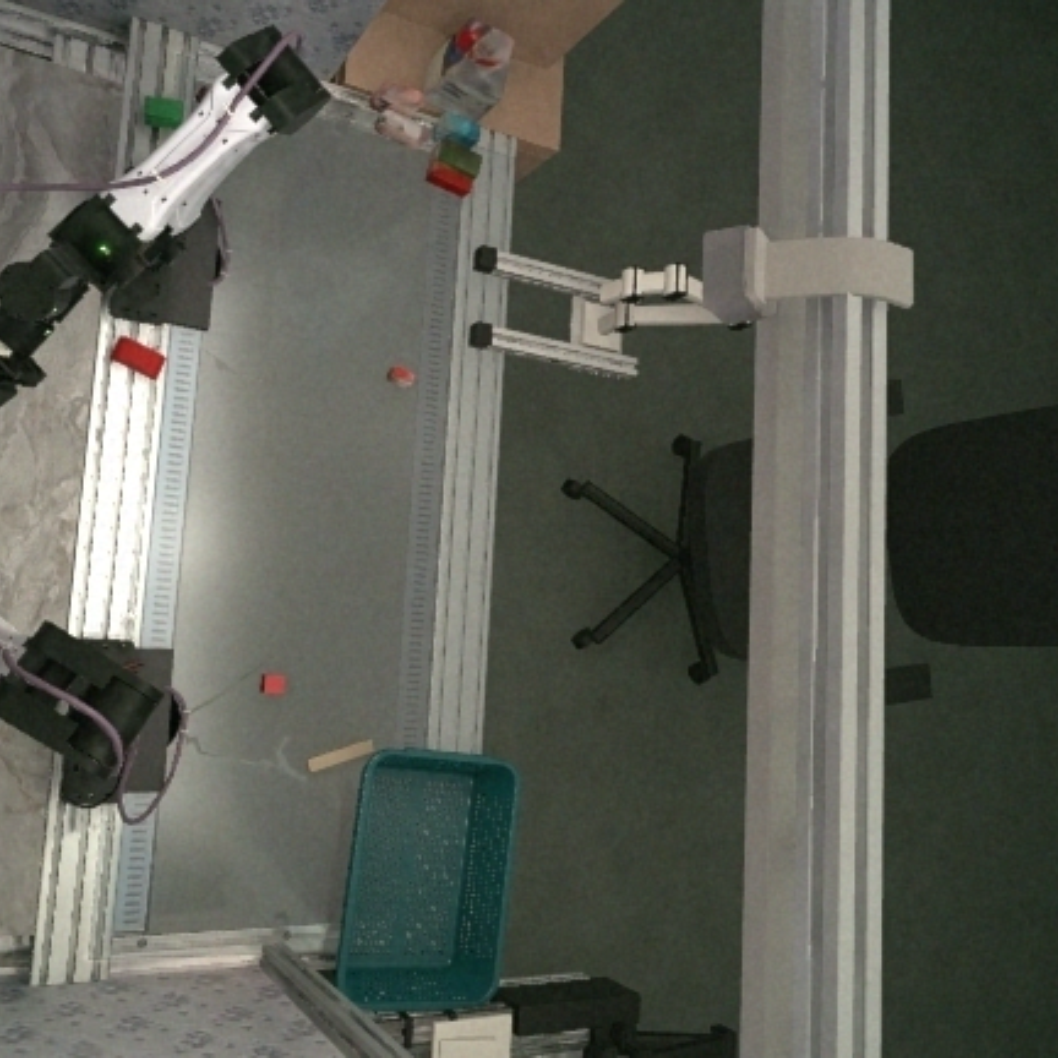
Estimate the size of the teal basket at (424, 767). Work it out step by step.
Real span ≈ 33.2 cm
Edge pixels: (413, 1010), (442, 752)
Apparent span = √((442 − 413)² + (1010 − 752)²) = 260 px
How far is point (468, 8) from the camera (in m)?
1.547
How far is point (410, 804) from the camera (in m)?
1.470
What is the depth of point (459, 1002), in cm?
138.3
